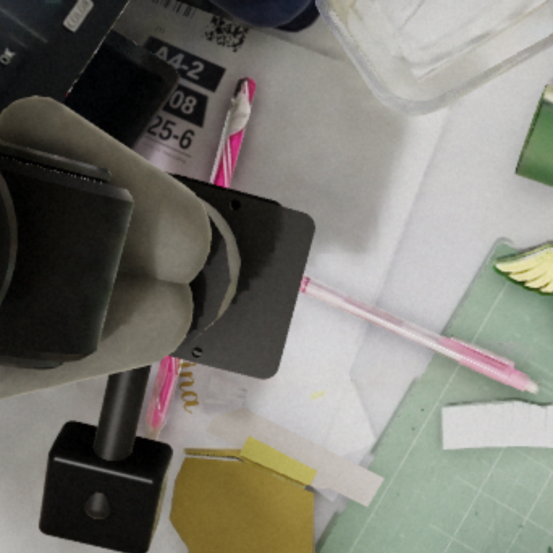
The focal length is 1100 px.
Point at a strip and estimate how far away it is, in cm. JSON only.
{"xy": [274, 440], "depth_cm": 52.0}
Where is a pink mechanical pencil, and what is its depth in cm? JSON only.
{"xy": [466, 351], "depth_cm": 52.3}
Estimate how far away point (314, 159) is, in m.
0.54
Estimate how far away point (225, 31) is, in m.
0.55
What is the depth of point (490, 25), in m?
0.53
